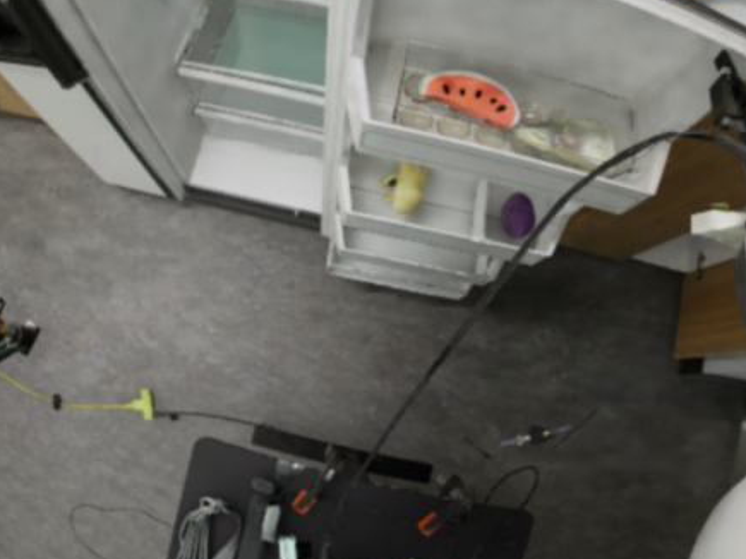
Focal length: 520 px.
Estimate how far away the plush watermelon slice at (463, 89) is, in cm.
65.7
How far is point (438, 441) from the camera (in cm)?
170.1
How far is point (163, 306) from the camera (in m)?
1.769
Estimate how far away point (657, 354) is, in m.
1.820
